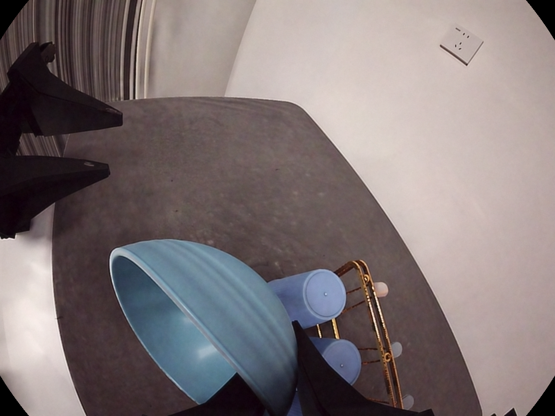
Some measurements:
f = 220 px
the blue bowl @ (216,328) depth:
2.2 in
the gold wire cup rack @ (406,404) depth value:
6.4 in
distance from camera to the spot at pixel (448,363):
14.4 in
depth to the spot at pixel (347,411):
1.8 in
